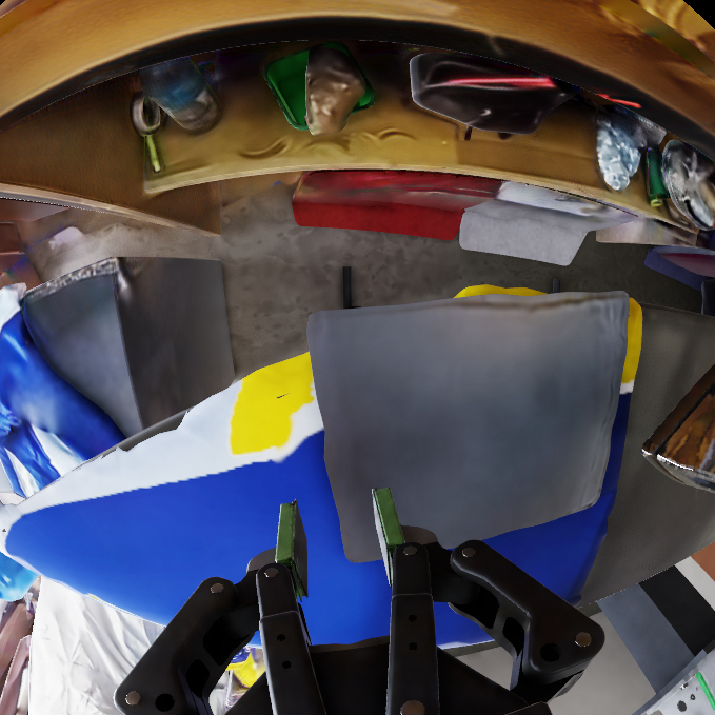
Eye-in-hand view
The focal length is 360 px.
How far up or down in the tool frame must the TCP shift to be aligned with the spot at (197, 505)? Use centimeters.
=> 2.1 down
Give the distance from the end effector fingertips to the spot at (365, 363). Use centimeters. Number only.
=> 6.9
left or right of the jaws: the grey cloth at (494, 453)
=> right
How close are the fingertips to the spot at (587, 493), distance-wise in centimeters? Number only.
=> 17.8
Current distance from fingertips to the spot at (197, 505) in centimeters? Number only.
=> 8.9
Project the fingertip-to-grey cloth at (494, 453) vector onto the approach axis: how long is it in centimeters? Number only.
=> 2.8
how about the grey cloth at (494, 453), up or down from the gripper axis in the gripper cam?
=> up
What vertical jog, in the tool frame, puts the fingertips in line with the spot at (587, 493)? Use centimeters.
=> 2.9 down
